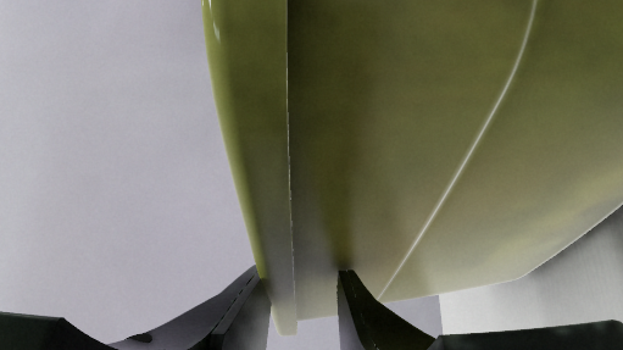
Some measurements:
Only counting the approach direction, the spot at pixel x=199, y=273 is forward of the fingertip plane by 0.167 metres.
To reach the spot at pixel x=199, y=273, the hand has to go left.
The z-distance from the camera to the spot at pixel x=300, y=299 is 0.177 metres.
